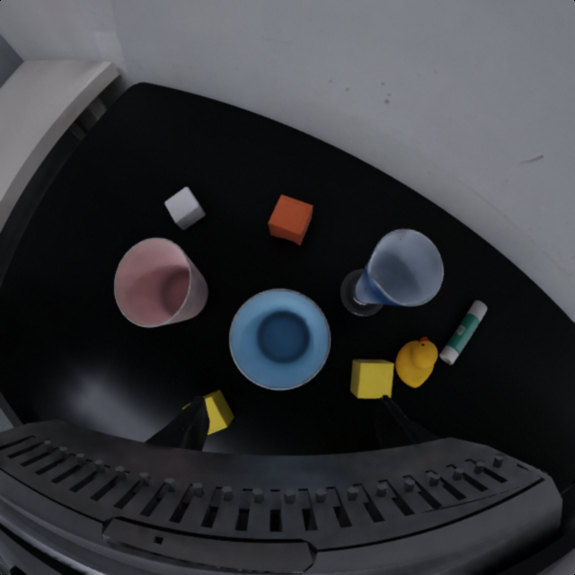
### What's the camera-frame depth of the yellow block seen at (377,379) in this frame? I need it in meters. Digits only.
0.244

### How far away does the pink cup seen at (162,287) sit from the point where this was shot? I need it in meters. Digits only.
0.288

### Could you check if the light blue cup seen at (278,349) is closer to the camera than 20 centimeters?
no

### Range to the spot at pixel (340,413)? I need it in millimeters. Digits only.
273

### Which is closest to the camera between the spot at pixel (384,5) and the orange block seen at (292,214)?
spot at pixel (384,5)

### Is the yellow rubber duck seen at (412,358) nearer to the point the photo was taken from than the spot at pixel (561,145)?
no

